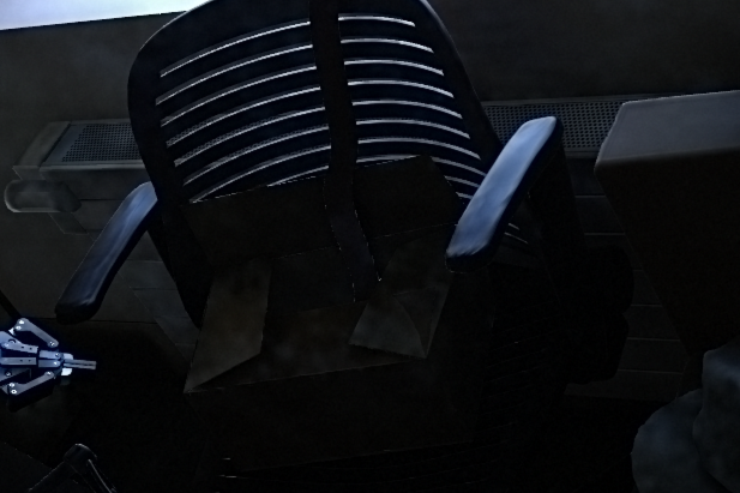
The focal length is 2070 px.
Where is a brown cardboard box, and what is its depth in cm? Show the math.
Position in the image: (281, 378)
Opposite edges: (199, 330), (492, 292)
Span in the image = √((492 − 199)² + (330 − 292)²) = 295 px
Real span ≈ 34.3 cm
Distance = focal length × real span / span in the image = 2070 × 34.3 / 295 = 240.7 cm
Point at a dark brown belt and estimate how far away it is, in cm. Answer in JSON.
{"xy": [319, 12], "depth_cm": 227.5}
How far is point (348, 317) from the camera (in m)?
2.30
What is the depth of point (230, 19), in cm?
237.4
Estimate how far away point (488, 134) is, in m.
2.19
